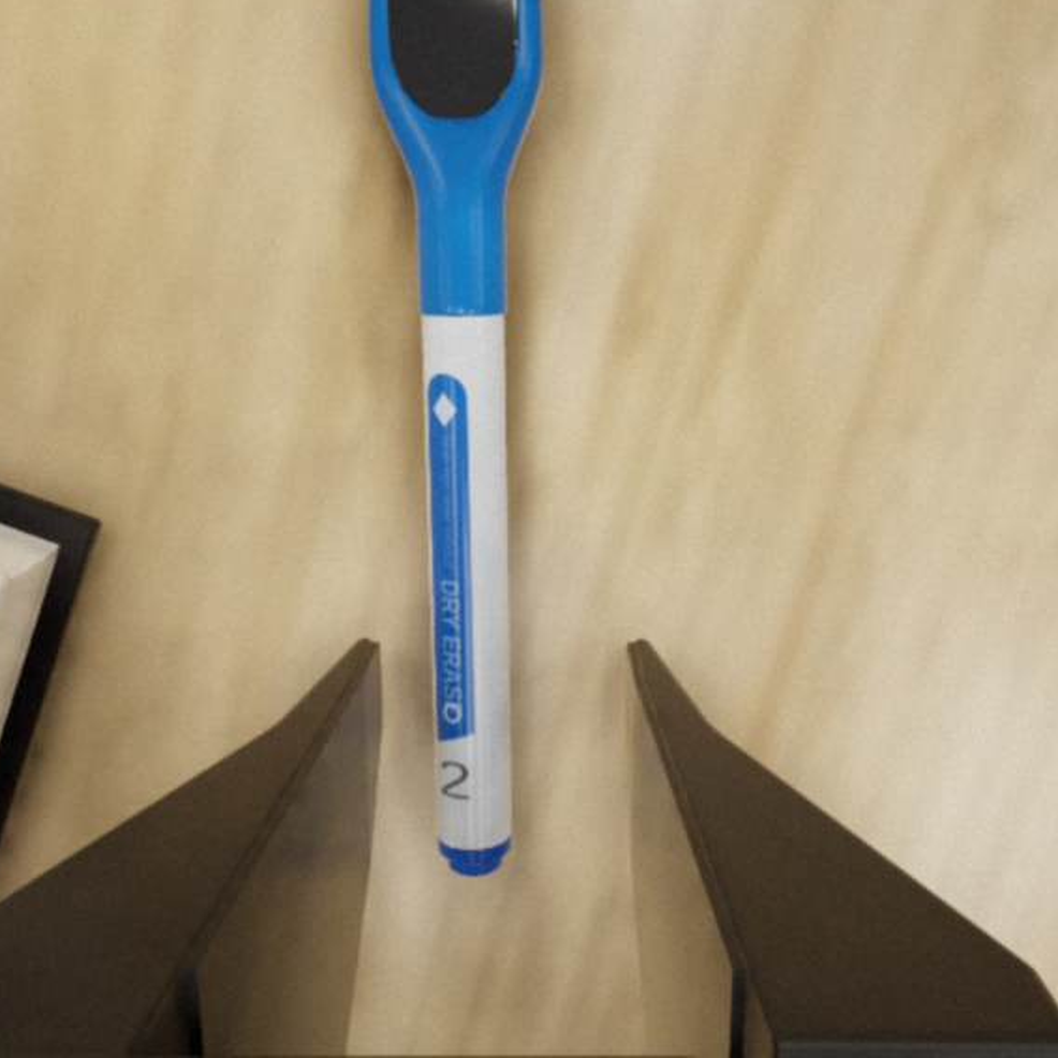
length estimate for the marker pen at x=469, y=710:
7.3cm
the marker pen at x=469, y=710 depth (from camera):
15.3cm
